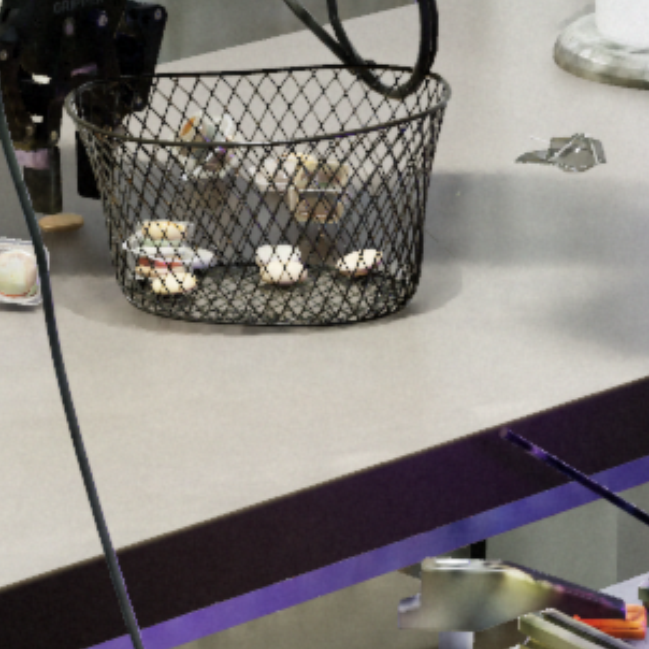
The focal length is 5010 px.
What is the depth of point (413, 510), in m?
2.331
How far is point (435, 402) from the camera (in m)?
2.398
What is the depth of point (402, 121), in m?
2.484
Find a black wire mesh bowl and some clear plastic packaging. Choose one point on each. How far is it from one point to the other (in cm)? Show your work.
Black wire mesh bowl: pixel (130, 295), depth ≈ 255.2 cm
Clear plastic packaging: pixel (579, 160), depth ≈ 279.7 cm
Difference across the image ≈ 26.0 cm
Depth difference = 279.7 - 255.2 = 24.5 cm
Straight-line distance = √(difference across the image² + depth difference²) = √(26.0² + 24.5²) = 35.7 cm
